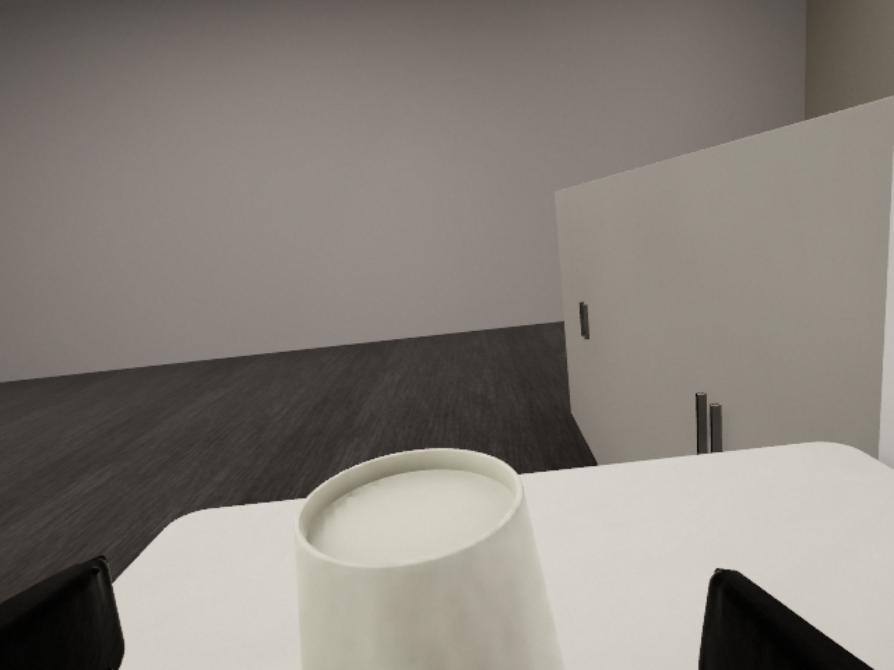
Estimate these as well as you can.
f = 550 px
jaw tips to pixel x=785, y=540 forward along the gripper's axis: 251 millimeters
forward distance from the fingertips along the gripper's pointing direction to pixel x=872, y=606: 185 millimeters
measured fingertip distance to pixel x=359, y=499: 52 millimeters
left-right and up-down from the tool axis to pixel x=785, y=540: right 223 millimeters, down 152 millimeters
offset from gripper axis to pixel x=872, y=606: right 235 millimeters, down 149 millimeters
